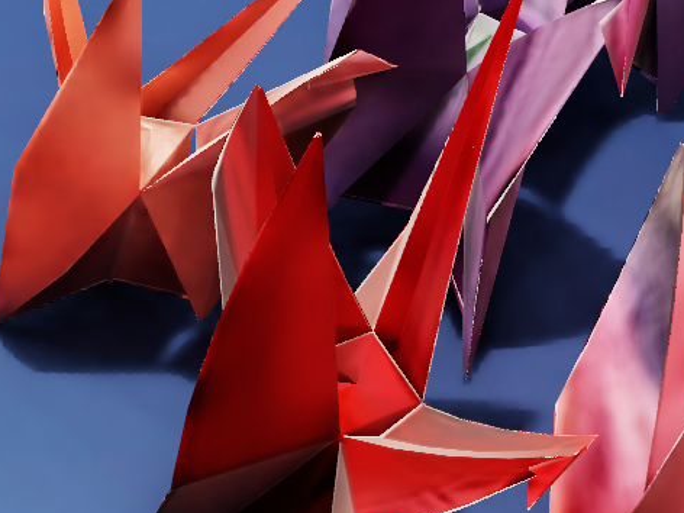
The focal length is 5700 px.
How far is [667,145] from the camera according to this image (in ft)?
2.13

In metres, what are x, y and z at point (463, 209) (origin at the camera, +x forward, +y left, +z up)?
(0.566, -0.012, 0.005)

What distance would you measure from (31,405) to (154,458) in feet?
0.05

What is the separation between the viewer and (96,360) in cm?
61.3

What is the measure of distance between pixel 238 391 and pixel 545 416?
7.0 centimetres

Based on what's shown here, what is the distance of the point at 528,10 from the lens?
0.61 m

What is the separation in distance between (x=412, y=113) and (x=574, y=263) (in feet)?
0.10

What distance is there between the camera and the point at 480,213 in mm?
606

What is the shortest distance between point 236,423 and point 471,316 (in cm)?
6.1

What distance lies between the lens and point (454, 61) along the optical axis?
60.6 centimetres

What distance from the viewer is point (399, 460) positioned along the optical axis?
1.833ft

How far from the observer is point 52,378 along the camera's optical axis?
610mm

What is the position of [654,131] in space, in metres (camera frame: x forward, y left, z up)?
(0.650, -0.036, 0.014)

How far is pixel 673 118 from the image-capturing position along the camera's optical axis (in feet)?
2.14

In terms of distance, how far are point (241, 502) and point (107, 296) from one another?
0.164ft

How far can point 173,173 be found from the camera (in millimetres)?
584

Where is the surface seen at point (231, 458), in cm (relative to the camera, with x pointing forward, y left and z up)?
(56.1, 1.1, -2.0)
